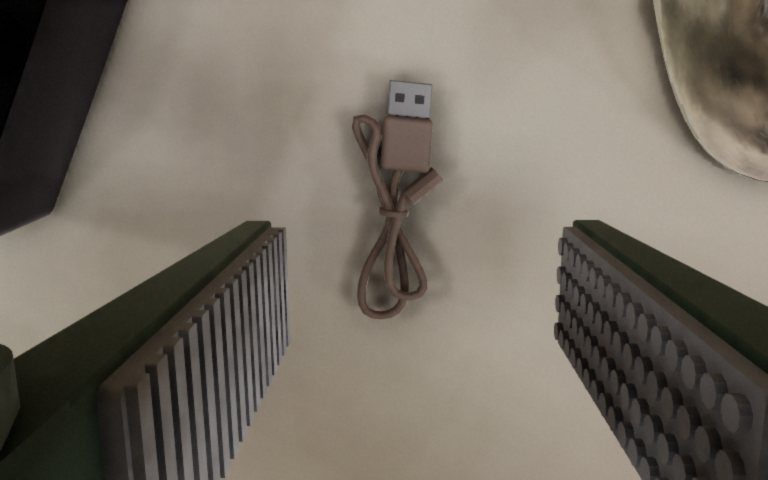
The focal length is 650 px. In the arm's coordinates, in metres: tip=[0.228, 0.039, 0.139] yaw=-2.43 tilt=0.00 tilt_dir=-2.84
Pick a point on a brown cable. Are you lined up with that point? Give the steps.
Brown cable: pixel (406, 109)
Going straight down, the gripper lands at: (415, 212)
Offset right in the picture ≈ -0.002 m
Offset up in the picture ≈ 0.030 m
Picture right, in the arm's axes = (cos(yaw), sin(yaw)) = (cos(-2.43), sin(-2.43)) = (-0.757, -0.653)
Picture up, in the arm's axes = (-sin(yaw), cos(yaw)) = (0.653, -0.757)
Move = offset right × picture right + offset up × picture up = -0.002 × (-0.757, -0.653) + 0.030 × (0.653, -0.757) = (0.021, -0.021) m
New position = tip + move = (0.228, 0.039) + (0.021, -0.021) = (0.249, 0.018) m
Distance to move = √(0.021² + (-0.021)²) = 0.030 m
Lined up (within 0.02 m)? 0.030 ≥ 0.02, so no
